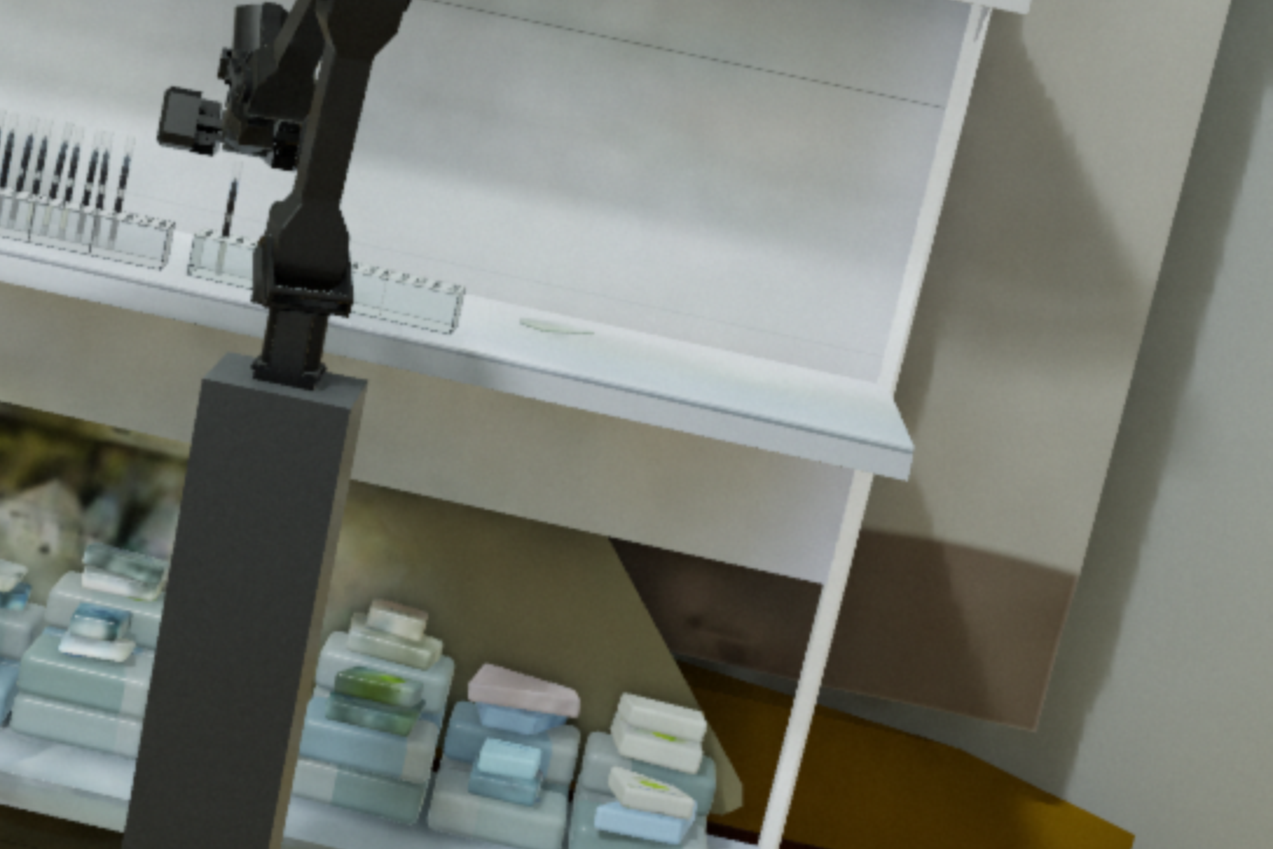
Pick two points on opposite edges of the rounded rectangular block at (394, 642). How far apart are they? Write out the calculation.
True span ≈ 11.4 cm
Opposite edges: (349, 630), (439, 654)
Span in the image = sqrt((439 - 349)^2 + (654 - 630)^2) = 93 px
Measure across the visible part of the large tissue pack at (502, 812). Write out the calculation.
True span ≈ 15.9 cm
Opposite edges: (433, 797), (566, 827)
Span in the image = sqrt((566 - 433)^2 + (827 - 797)^2) = 136 px
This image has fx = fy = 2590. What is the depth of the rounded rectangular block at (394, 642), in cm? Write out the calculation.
Distance from the camera = focal length * true span / span in the image = 2590 * 11.4 / 93 = 317.5 cm
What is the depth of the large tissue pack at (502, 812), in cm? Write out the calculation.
Distance from the camera = focal length * true span / span in the image = 2590 * 15.9 / 136 = 302.8 cm
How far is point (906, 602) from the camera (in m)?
3.216
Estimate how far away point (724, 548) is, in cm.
314.8
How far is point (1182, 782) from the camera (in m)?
3.322
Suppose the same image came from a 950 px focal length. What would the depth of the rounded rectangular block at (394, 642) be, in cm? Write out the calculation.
Distance from the camera = focal length * true span / span in the image = 950 * 11.4 / 93 = 116.5 cm
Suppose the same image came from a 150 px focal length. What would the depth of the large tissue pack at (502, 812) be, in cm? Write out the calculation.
Distance from the camera = focal length * true span / span in the image = 150 * 15.9 / 136 = 17.5 cm
